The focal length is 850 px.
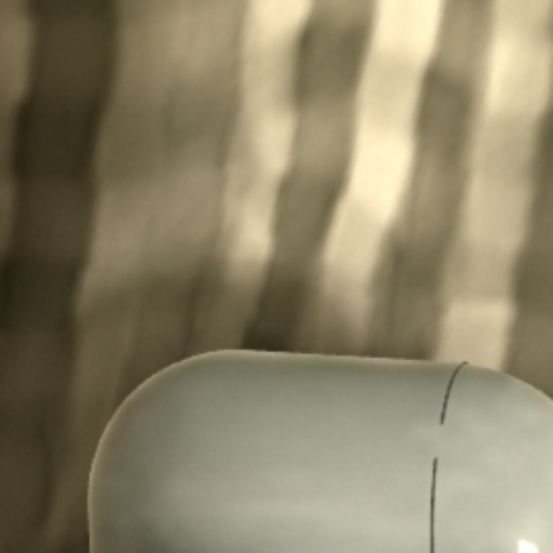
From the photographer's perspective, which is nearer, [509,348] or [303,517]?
[303,517]

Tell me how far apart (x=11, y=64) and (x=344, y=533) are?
0.07 meters

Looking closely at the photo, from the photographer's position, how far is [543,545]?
0.216 feet

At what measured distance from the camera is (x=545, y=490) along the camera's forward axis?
0.07 meters

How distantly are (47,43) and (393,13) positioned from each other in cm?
4.7

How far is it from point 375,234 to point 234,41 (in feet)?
0.11

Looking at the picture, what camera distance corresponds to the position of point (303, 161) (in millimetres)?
120

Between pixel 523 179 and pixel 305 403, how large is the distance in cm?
6.1

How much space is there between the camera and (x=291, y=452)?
73 millimetres

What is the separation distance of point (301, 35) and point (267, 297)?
3.7 centimetres

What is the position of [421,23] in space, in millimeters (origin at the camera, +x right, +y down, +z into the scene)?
(21, -36, 120)

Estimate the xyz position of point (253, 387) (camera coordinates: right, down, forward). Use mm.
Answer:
(-2, 10, 78)

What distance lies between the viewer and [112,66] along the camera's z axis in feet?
0.36

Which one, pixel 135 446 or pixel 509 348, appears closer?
pixel 135 446

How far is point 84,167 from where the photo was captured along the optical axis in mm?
112

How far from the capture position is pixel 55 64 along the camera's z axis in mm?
109

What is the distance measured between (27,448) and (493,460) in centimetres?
7.3

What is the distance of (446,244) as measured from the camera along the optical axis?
12.3 centimetres

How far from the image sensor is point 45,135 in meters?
0.11

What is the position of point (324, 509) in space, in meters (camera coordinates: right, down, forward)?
(0.004, 0.019, 0.071)
